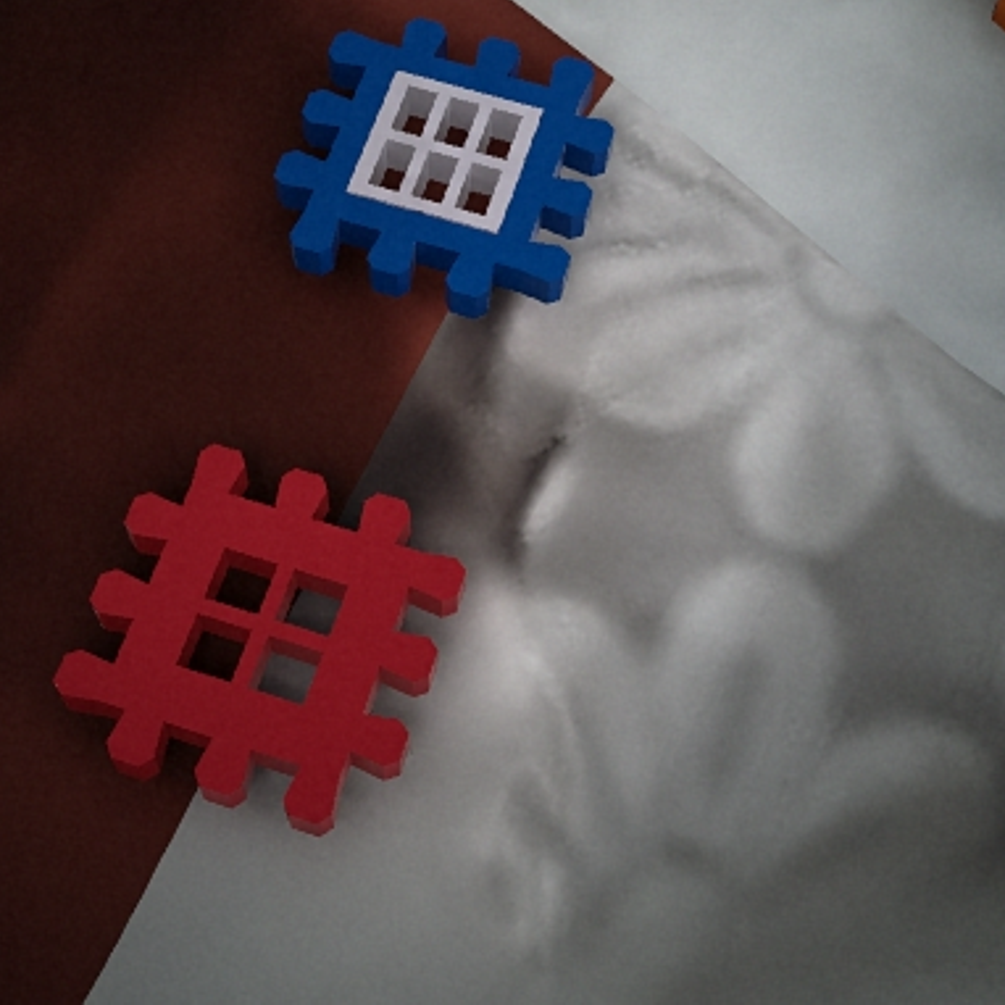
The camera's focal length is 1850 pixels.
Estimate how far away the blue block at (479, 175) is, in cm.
29.6
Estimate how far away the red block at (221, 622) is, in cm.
25.6
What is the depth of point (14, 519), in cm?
26.8
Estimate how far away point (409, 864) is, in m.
0.25
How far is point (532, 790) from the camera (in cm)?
25.1
